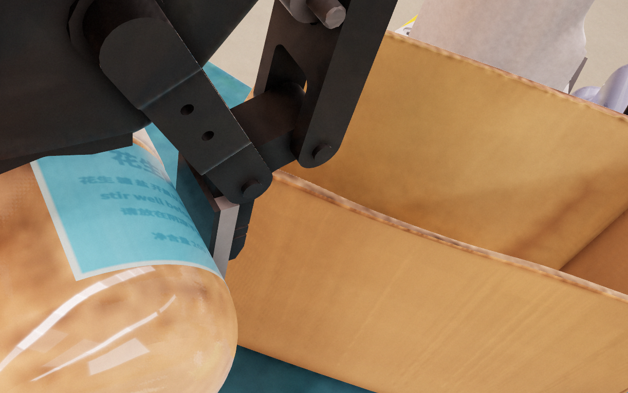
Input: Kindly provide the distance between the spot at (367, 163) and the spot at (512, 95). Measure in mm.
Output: It's about 106 mm.
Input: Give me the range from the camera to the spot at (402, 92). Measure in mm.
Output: Roughly 367 mm from the viewpoint.
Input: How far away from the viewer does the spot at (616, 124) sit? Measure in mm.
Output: Its depth is about 347 mm.
